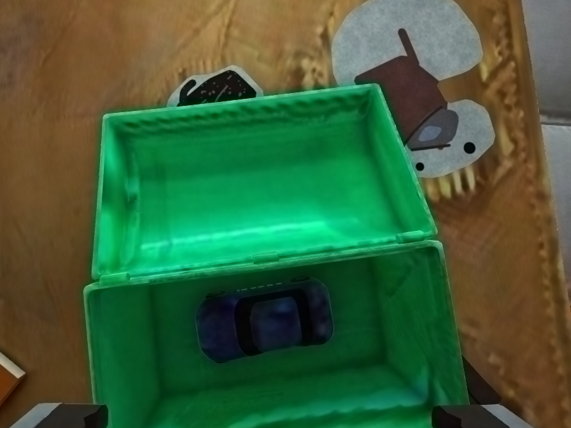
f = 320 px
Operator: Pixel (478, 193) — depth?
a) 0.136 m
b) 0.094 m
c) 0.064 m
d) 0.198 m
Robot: d
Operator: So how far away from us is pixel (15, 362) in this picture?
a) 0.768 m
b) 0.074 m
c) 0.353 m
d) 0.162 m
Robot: d
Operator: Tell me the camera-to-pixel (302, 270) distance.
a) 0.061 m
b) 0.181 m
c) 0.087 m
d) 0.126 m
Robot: b
